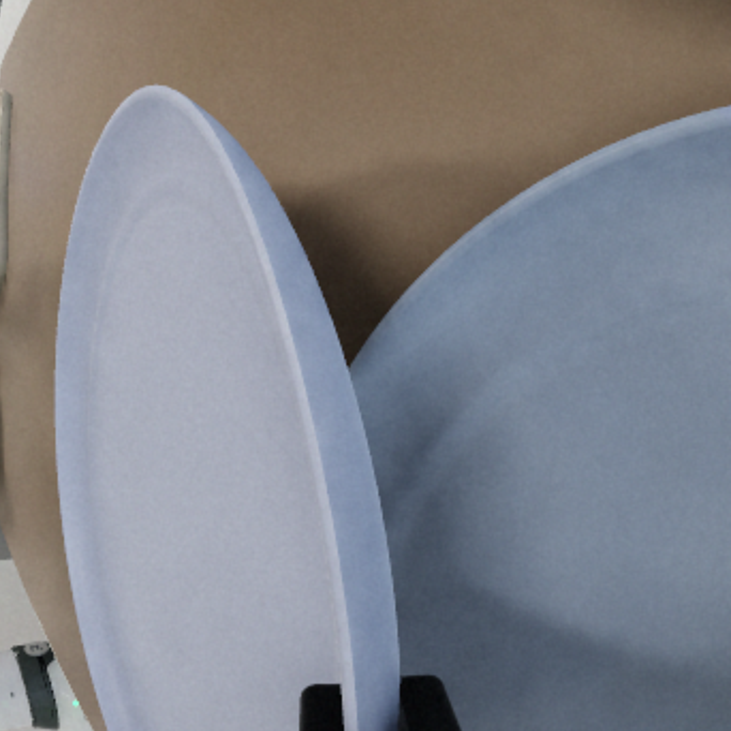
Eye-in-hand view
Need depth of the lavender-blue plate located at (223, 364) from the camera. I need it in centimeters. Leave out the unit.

11.5

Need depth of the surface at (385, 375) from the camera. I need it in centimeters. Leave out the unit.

12.8

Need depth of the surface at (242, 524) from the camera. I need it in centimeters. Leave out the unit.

11.0

